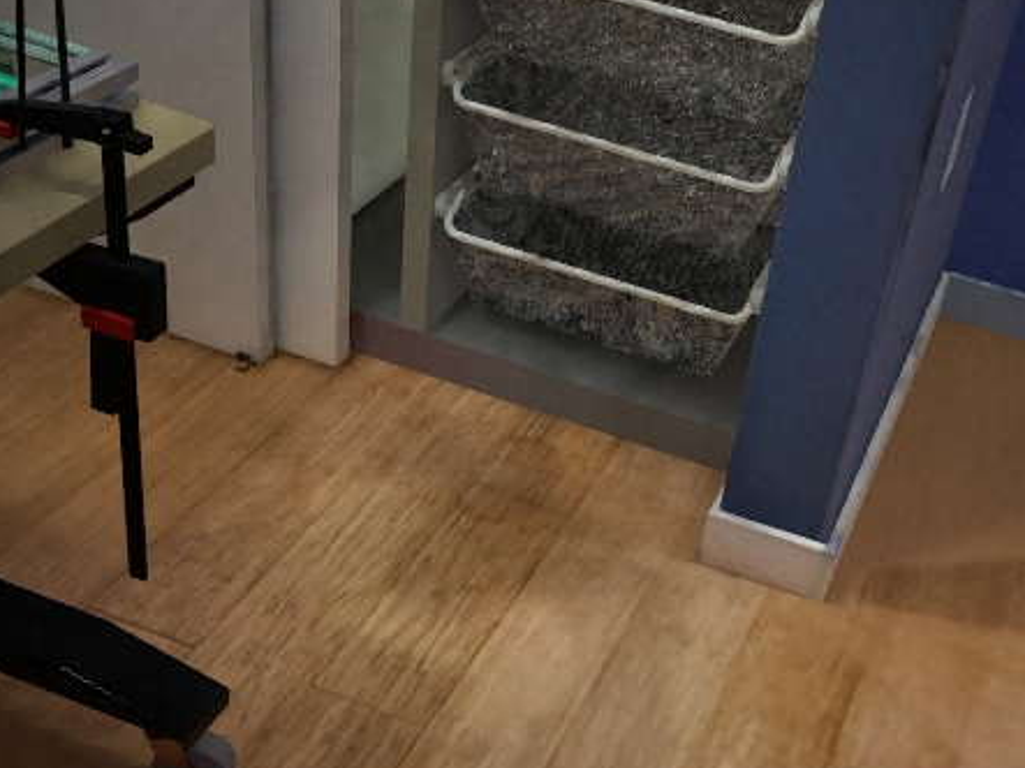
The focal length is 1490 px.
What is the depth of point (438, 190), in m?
1.968
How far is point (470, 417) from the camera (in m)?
2.046
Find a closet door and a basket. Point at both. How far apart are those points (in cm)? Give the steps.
Closet door: pixel (311, 241), depth ~ 198.0 cm
Basket: pixel (804, 45), depth ~ 185.5 cm
Gap across the image ~ 69.1 cm
Depth gap = 198.0 - 185.5 = 12.5 cm
Straight-line distance = sqrt(gap across the image**2 + depth gap**2) = sqrt(69.1**2 + 12.5**2) = 70.2 cm
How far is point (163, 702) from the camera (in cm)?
138.2
